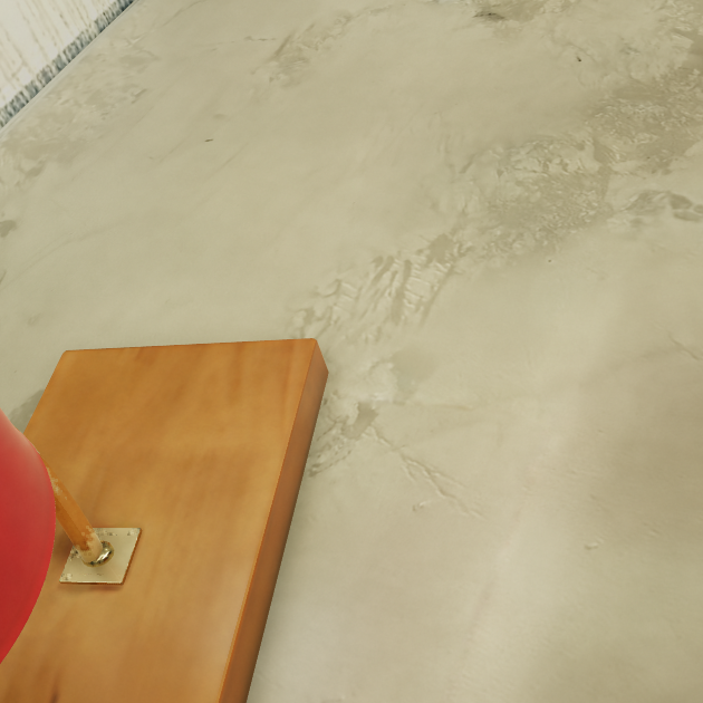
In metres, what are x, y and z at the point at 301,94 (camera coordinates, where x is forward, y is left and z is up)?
(0.597, 0.030, 0.152)

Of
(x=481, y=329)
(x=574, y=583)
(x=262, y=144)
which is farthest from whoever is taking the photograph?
(x=262, y=144)

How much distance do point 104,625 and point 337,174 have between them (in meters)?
0.276

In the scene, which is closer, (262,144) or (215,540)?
(215,540)

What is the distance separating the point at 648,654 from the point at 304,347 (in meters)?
0.174

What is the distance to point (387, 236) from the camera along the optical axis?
482 mm

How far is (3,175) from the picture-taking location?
0.615m

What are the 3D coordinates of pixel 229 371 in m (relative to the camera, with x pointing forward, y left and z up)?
(0.410, 0.050, -0.008)

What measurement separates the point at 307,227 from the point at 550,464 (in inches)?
7.66

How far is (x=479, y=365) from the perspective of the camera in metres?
0.409

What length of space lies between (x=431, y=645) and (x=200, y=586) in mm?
79

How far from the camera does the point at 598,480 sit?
357 millimetres

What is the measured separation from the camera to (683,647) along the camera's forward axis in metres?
0.308

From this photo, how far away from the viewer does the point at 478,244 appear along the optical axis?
0.461m

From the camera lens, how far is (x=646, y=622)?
0.316 meters

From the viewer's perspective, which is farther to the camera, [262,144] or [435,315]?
[262,144]

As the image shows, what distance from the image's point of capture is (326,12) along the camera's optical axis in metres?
0.662

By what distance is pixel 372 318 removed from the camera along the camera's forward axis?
444 mm

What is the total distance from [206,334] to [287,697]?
188 mm

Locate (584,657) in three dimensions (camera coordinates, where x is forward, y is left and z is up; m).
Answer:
(0.313, -0.071, -0.094)

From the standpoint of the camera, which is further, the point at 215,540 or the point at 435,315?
the point at 435,315

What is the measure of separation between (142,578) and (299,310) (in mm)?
156

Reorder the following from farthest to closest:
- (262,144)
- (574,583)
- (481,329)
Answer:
(262,144), (481,329), (574,583)
